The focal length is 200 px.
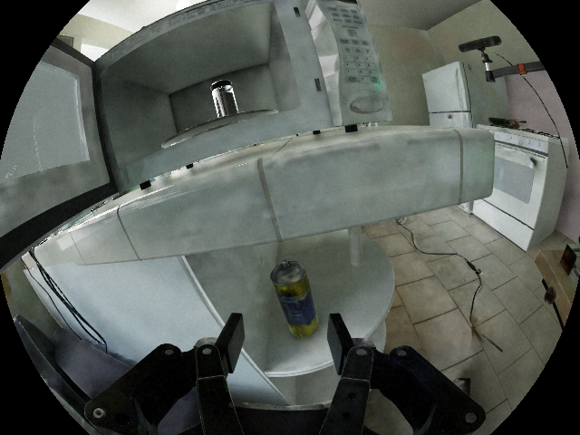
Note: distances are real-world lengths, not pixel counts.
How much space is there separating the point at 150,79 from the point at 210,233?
1.629 feet

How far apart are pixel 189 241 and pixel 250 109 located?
0.538 meters

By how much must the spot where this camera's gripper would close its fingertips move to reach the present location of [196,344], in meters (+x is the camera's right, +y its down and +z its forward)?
(-0.046, -0.005, -0.040)

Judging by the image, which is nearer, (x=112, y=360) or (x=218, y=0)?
(x=218, y=0)

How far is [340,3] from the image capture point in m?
0.188

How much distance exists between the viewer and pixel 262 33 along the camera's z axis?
313 millimetres

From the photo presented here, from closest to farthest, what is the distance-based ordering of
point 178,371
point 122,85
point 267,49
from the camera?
point 178,371, point 122,85, point 267,49

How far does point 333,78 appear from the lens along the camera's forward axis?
0.248 m

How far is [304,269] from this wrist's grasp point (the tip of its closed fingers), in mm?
177

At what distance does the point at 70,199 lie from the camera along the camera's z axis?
0.150 m

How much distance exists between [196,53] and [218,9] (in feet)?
0.500

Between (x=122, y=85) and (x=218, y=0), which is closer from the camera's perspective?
(x=218, y=0)

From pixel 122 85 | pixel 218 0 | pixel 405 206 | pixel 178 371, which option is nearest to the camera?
pixel 178 371

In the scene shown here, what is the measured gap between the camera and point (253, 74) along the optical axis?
516 millimetres

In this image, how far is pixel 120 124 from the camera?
0.924 ft

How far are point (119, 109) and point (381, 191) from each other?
0.483 metres

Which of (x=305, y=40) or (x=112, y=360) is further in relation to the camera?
(x=112, y=360)

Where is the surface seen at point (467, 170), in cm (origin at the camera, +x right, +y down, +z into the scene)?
(14.3, -3.8, 11.7)

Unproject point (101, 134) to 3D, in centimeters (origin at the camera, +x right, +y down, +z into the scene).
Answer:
(-34.5, -15.1, 23.5)

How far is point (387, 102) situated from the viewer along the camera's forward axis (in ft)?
0.875

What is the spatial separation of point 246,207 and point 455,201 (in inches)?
6.56

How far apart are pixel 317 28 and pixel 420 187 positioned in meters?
0.295

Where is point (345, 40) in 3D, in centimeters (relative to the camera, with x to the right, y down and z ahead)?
(8.4, -26.7, 21.7)

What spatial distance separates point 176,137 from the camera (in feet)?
1.007

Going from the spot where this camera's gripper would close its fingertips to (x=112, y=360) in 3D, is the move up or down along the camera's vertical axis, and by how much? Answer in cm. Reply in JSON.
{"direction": "down", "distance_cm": 29.5}

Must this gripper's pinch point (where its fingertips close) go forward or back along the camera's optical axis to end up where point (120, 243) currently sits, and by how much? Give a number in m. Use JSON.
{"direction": "forward", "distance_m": 0.040}

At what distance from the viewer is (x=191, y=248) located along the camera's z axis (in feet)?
0.520
